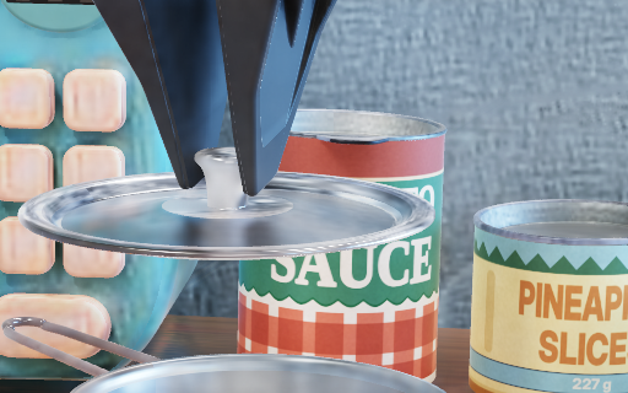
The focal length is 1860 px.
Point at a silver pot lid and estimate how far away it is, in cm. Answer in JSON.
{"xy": [242, 229], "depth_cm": 42.2}
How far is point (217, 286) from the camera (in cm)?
68.8
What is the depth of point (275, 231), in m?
0.422
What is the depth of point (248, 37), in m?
0.411
